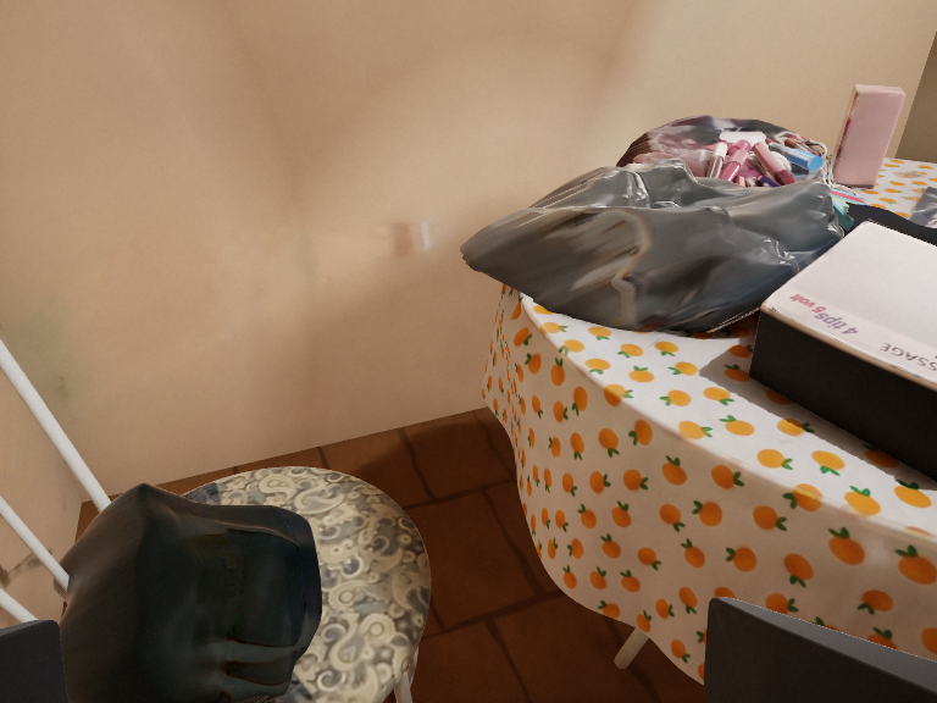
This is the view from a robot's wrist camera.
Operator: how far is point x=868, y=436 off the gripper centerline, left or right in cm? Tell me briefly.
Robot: Measured left/right from the fingertips, point x=868, y=436 sits 26.8 cm right.
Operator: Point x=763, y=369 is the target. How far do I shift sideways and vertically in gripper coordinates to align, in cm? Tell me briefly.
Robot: The gripper should go 22.5 cm right and 3.7 cm down.
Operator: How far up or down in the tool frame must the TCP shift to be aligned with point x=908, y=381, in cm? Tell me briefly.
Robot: Move the gripper 2.8 cm down.
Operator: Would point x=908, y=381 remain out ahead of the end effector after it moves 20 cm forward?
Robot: yes
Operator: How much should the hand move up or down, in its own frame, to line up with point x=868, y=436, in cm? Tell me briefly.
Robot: You'd move 6.9 cm down.
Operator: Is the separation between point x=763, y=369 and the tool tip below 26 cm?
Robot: no
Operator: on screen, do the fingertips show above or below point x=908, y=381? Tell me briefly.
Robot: The fingertips appear below point x=908, y=381 in the picture.
